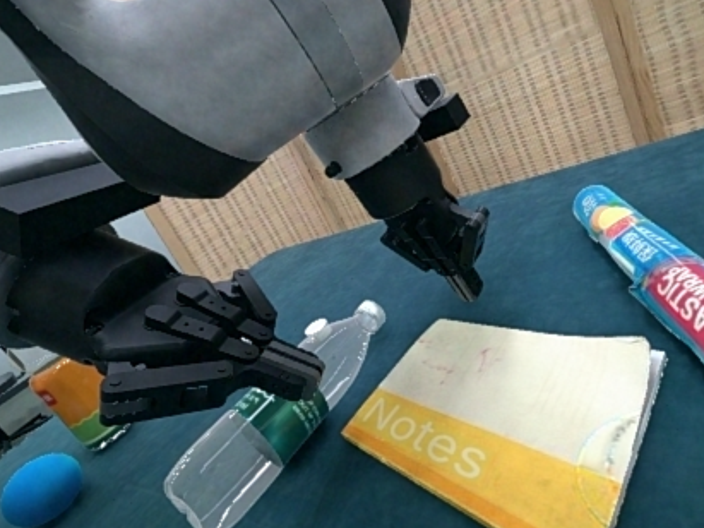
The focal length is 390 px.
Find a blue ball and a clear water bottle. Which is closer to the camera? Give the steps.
Blue ball: pixel (48, 475), depth ≈ 40.6 cm
Clear water bottle: pixel (249, 427), depth ≈ 30.9 cm
Depths: 30.9 < 40.6
Closer to the camera: clear water bottle
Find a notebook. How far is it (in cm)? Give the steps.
Pixel: (586, 403)
Endpoints: (466, 514), (577, 336)
Size in the image = √((577 − 466)² + (514 − 336)²) = 210 px
Physical size ≈ 14.6 cm
Depth = focal length × physical size ÷ size in the image = 390 × 14.6 ÷ 210 = 27.1 cm
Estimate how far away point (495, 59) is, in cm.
91.1
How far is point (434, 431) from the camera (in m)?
0.287
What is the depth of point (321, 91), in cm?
20.2
